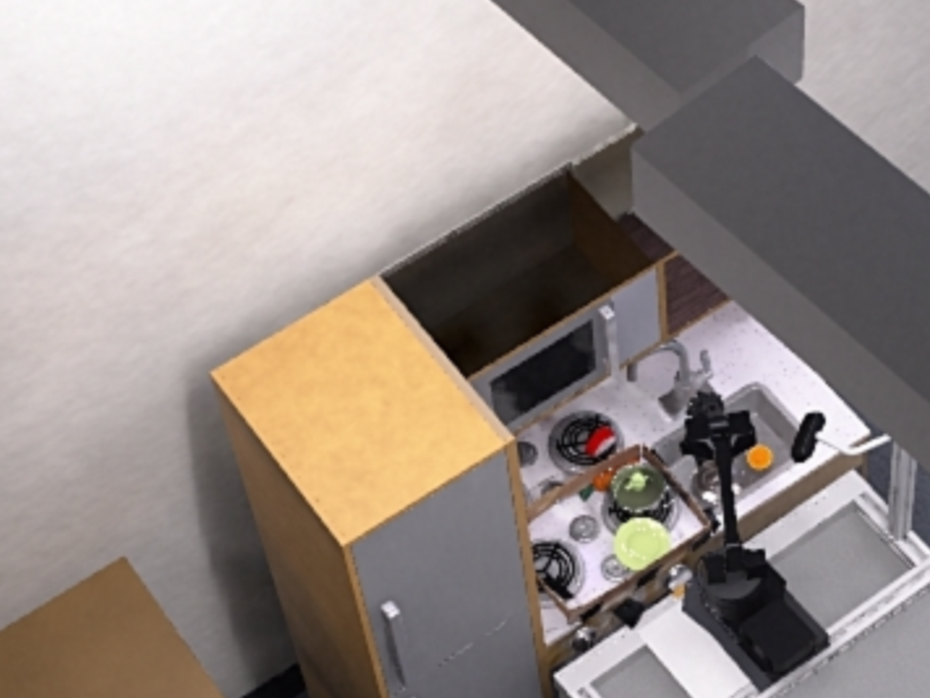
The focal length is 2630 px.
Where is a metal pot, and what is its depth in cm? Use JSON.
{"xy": [641, 498], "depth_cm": 437.6}
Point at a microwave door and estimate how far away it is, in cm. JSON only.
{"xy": [536, 375], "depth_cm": 392.3}
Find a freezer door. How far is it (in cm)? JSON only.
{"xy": [450, 597], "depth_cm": 395.1}
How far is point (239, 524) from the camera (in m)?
4.350
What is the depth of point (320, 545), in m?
3.801
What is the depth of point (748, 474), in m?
4.491
